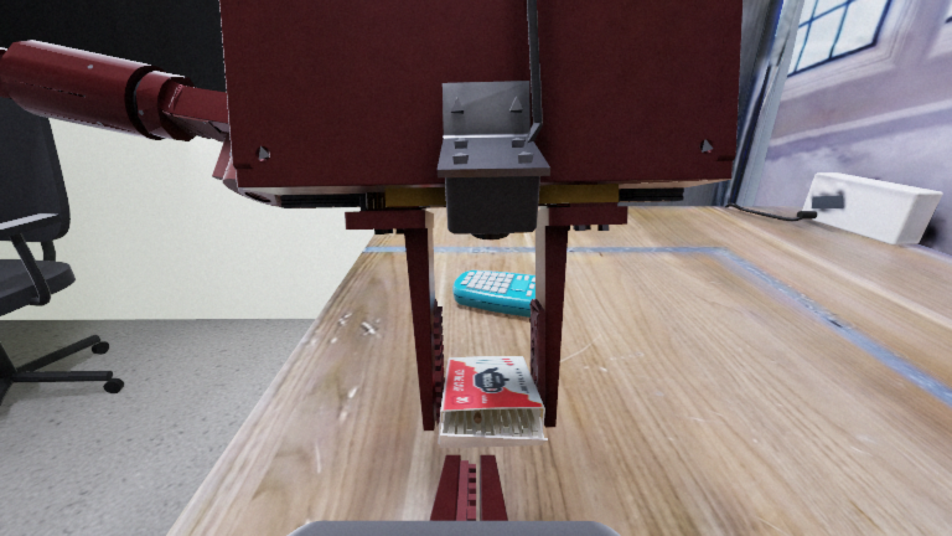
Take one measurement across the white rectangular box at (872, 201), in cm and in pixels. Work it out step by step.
Physical size ≈ 8.0 cm
Edge pixels: (866, 236), (876, 180)
Size in pixels = √((876 - 866)² + (236 - 180)²) = 57 px
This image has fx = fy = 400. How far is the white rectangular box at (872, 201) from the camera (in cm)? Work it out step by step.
Distance from the camera = focal length · physical size / size in pixels = 400 · 8.0 / 57 = 56.1 cm
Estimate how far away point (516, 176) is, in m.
0.098
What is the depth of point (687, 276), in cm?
45.2
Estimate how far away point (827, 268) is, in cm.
47.1
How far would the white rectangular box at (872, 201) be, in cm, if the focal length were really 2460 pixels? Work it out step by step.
Distance from the camera = focal length · physical size / size in pixels = 2460 · 8.0 / 57 = 345.3 cm
